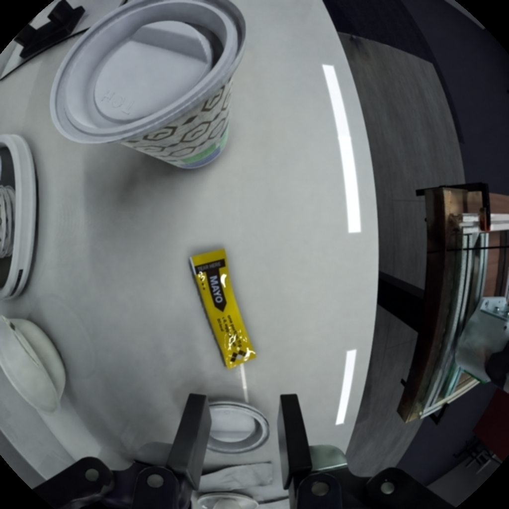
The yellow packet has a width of 2.7cm.
